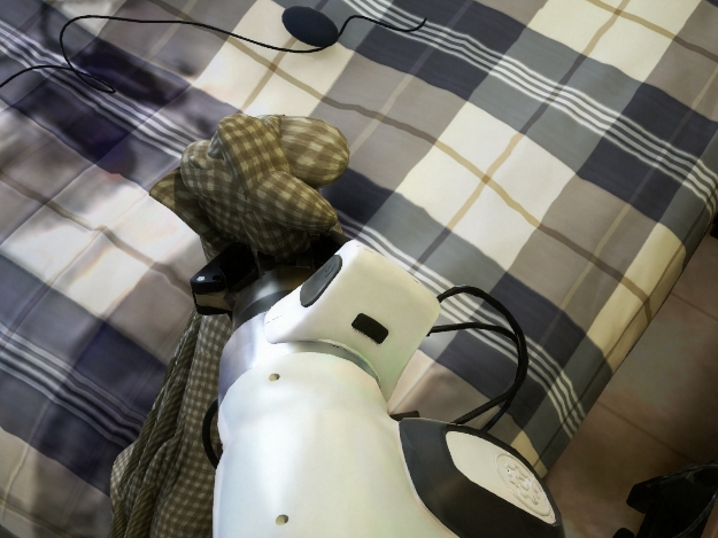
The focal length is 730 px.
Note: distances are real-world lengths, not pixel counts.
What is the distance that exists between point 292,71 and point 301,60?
0.021 metres

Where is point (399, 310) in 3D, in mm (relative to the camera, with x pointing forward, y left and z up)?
(380, -21, -22)

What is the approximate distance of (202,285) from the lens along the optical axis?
48.5cm

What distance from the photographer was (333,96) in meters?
0.925

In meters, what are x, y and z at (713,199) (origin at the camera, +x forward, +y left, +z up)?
(0.911, -0.443, 0.087)

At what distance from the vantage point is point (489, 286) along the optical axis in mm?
828

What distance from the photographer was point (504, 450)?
0.369 meters

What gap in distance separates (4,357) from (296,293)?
1.687ft

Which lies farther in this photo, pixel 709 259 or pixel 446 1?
pixel 709 259

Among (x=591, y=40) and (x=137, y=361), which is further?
(x=591, y=40)

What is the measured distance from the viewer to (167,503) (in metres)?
0.656

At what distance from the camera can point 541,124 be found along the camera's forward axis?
0.901 m

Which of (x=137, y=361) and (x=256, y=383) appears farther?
(x=137, y=361)

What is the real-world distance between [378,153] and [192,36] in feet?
1.023

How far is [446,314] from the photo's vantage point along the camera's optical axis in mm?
807

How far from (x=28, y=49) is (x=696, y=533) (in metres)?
1.016

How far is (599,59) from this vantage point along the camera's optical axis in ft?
3.113
